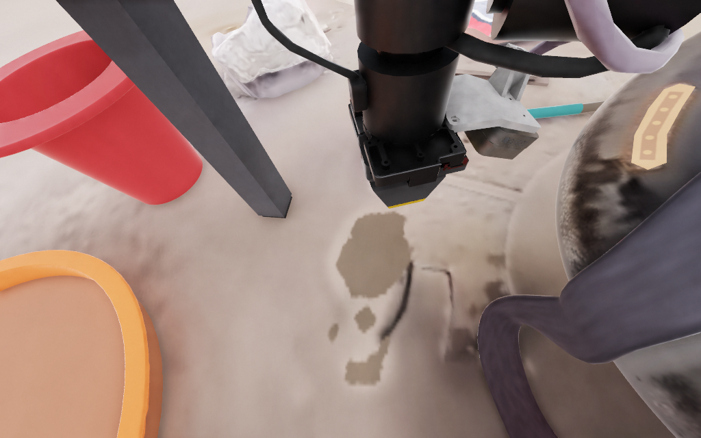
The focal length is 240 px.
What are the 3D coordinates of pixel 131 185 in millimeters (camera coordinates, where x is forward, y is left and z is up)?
(362, 325, 49)

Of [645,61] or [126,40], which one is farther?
[126,40]

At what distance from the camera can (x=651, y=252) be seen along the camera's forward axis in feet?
0.408

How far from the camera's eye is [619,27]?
0.090 meters

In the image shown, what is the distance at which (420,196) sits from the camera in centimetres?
21.6

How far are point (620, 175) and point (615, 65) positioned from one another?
0.124 m

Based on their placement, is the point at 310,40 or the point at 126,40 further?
the point at 310,40

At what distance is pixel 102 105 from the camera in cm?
24.7

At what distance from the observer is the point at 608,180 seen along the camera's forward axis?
158 millimetres

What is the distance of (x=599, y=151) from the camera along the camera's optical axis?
0.170 m

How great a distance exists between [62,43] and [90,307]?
0.362 metres

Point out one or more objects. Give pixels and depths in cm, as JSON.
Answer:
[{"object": "teal hose", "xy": [534, 111], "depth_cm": 37.9}]

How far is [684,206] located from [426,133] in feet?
0.446

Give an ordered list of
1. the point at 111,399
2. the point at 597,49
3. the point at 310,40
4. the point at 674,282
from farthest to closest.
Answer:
the point at 310,40
the point at 111,399
the point at 674,282
the point at 597,49

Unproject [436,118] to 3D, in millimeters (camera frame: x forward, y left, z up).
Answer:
(151, -53, 63)

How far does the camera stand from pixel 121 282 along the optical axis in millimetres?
288

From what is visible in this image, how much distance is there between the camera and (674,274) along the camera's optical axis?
11.7 cm
